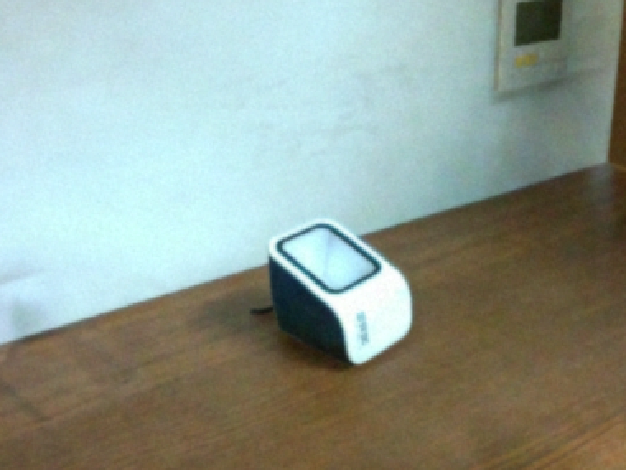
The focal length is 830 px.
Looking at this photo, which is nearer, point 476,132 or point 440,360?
point 440,360

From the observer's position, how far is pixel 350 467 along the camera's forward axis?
60.2 centimetres

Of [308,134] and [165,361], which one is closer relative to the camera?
[165,361]

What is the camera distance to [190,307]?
0.837m

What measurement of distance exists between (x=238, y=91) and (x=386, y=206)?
0.246 metres

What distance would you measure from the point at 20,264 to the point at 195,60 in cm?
24.5

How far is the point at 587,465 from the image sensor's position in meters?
0.587

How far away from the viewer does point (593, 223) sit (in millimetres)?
983

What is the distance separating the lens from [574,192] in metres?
1.080

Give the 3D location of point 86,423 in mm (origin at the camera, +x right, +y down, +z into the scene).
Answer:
(-177, 147, 671)

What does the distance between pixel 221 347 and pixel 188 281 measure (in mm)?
130

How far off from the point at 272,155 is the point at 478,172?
30.5 centimetres

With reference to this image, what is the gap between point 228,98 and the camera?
83.1 centimetres

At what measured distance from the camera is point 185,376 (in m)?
0.724

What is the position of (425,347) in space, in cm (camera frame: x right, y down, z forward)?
(10.2, 10.1, 74.7)

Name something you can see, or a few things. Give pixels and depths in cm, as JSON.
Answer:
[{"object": "barcode scanner", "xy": [307, 263], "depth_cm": 77.6}]

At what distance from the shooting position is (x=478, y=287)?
846mm

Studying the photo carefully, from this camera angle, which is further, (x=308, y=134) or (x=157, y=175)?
(x=308, y=134)
